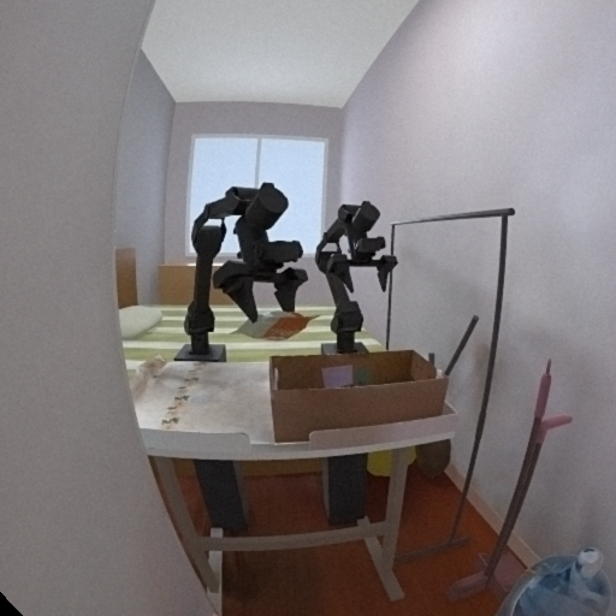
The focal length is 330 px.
Query: distance from camera to the blue water bottle at column 563, row 584?
A. 809 mm B. 397 mm
Result: B
Query: Is the separation between the dark clothes rail at column 490, row 368 and the camera under 1300 mm?
A. Yes B. No
Result: A
Query: What's the depth to the spot at pixel column 535, row 451?
A. 1067 mm B. 1862 mm C. 611 mm
Result: C
Query: Is the spot at pixel column 300, row 329 in excess of 1200 mm from the lens?
A. No B. Yes
Result: A
